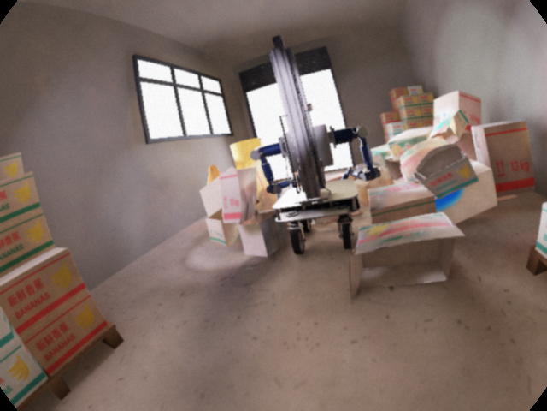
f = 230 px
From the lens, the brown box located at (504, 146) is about 80 centimetres away.
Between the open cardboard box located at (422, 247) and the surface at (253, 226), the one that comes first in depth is the open cardboard box located at (422, 247).
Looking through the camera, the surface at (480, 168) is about 96 centimetres away.
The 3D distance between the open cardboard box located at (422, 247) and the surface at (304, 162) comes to 78 centimetres.
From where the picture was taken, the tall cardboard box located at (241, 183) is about 134 centimetres away.
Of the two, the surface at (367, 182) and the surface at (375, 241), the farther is the surface at (367, 182).
